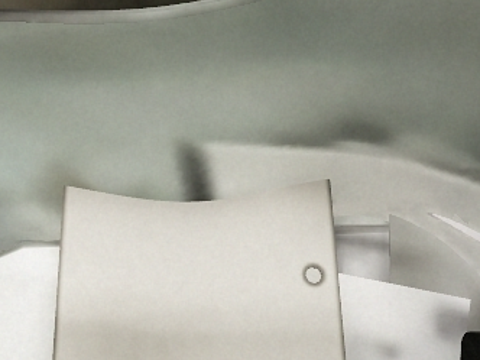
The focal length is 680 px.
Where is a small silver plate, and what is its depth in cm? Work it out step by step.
Position in the image: (139, 279)
Opposite edges: (54, 317), (342, 317)
Size in pixels = 342 - 54 = 288 px
Actual size: about 7.2 cm
Depth = focal length * actual size / size in pixels = 680 * 7.2 / 288 = 17.0 cm
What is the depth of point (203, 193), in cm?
17.8
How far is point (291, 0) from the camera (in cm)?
11.6
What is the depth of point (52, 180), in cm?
18.2
